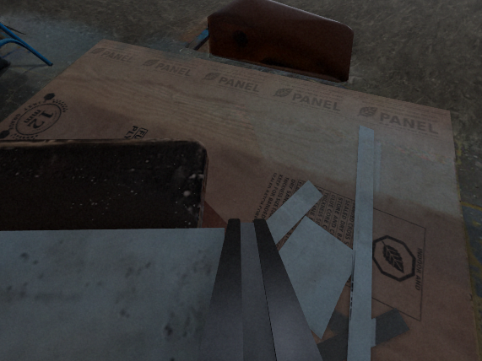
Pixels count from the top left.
Prompt: Alignment to the surface at (64, 157), two components please: lateral and vertical. Don't use digits.
Response: six inches to the left and one inch up

Prompt: how far forward must the claw go to be level with the surface at (51, 218)
Don't use digits.
Response: two inches

Prompt: How much approach distance remains between the fingertips and the surface at (64, 157)? Don't use digits.
Response: three inches

Prompt: What forward distance along the gripper's pointing direction separates the fingertips from the surface at (132, 199)? Don't use digits.
Response: two inches

Prompt: How far left or right of the fingertips is the surface at (51, 218)? Don't use digits.
Response: five inches to the left

